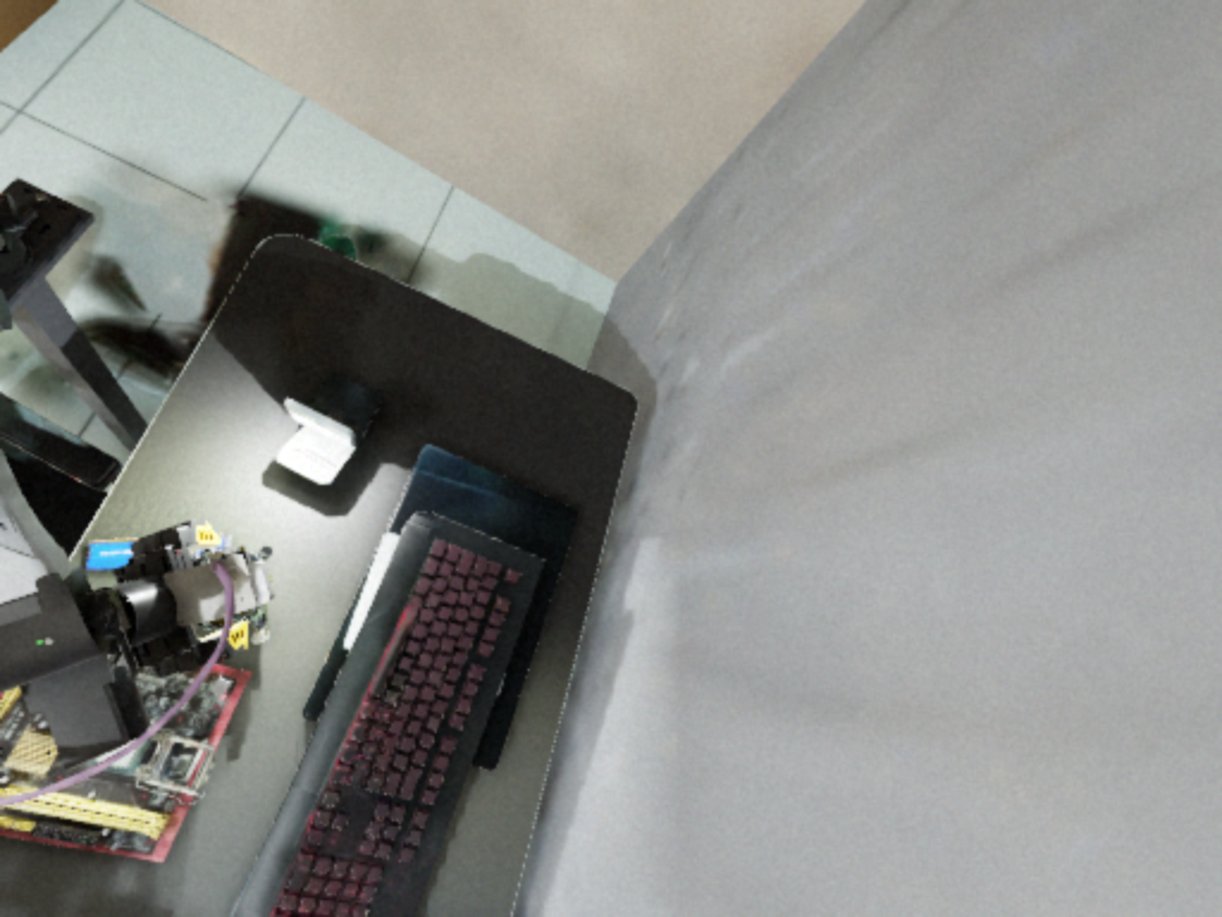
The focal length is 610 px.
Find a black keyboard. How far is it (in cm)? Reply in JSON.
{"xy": [390, 688], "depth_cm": 71.6}
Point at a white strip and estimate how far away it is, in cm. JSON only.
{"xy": [387, 543], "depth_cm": 78.9}
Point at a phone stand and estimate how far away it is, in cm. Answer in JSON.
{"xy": [313, 447], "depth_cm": 74.3}
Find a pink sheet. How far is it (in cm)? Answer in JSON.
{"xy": [153, 856], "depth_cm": 63.1}
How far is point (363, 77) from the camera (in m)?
1.634
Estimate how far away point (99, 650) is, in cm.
43.2
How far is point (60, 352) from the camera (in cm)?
86.0
